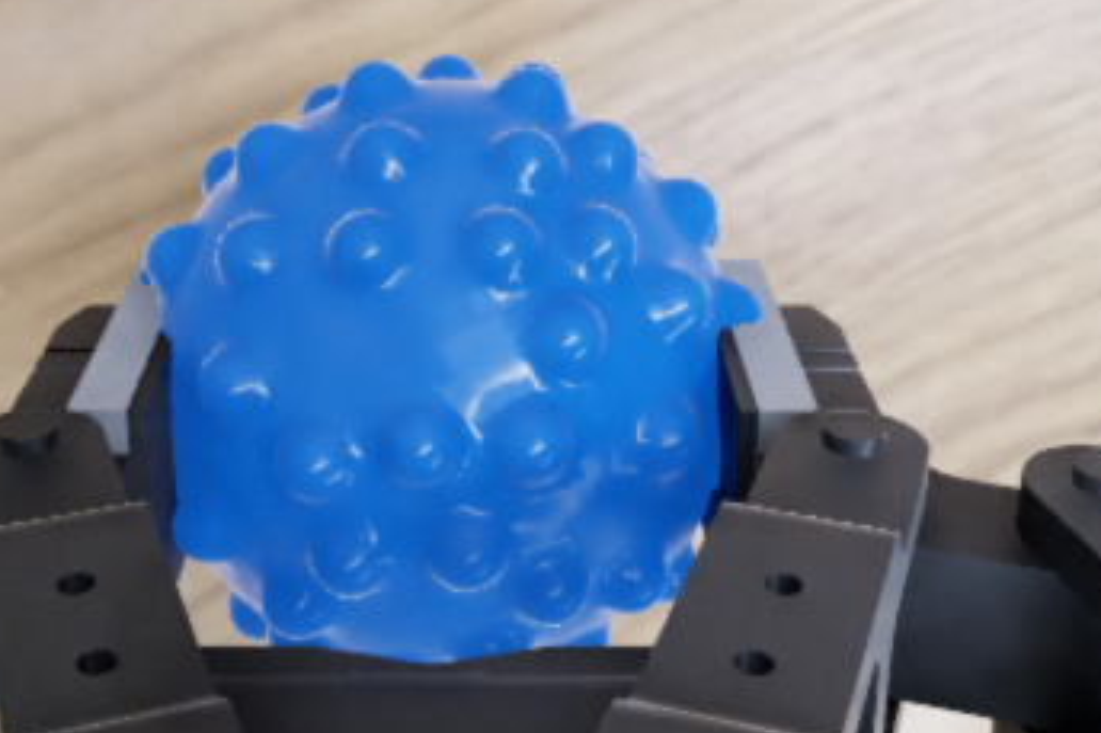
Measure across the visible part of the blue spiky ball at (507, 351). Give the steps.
Real size ≈ 5.0 cm
Endpoints: (170, 386), (722, 329)
Apparent size = sqrt((722 - 170)^2 + (386 - 329)^2) = 555 px
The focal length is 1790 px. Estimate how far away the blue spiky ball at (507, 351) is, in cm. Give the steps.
Distance = focal length * real size / apparent size = 1790 * 5.0 / 555 = 16.1 cm
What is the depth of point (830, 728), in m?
0.100
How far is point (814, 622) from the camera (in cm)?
10.9
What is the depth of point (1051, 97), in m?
0.245
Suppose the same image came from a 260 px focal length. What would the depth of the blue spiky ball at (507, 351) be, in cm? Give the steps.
Distance = focal length * real size / apparent size = 260 * 5.0 / 555 = 2.3 cm
